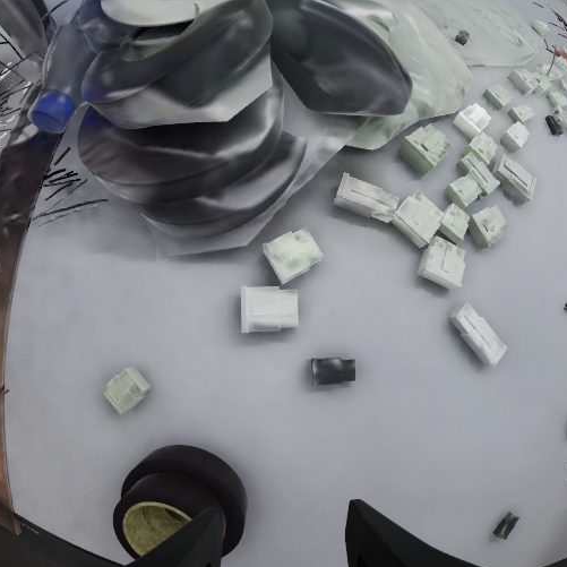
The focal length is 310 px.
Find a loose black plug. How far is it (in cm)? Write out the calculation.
Pixel: (345, 367)
Endpoints: (311, 372), (355, 370)
Size in pixels = √((355 − 311)² + (372 − 370)²) = 44 px
Real size ≈ 1.9 cm
Distance from the camera = focal length × real size / size in pixels = 310 × 1.9 / 44 = 13.4 cm
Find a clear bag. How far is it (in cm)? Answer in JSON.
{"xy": [199, 66], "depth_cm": 7.5}
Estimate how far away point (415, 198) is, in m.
0.135
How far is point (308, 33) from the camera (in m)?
0.092
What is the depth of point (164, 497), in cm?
10.3
